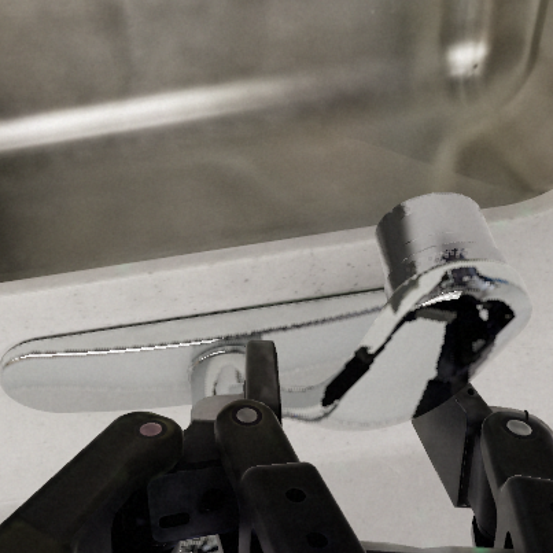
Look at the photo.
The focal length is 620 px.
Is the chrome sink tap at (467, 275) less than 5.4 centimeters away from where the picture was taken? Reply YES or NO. NO
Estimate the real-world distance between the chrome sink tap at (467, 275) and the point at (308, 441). Approx. 34.4 centimeters
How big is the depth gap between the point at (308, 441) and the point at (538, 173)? Approx. 9.7 centimeters
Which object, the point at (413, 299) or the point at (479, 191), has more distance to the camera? The point at (479, 191)
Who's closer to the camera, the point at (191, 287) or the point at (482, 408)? The point at (482, 408)
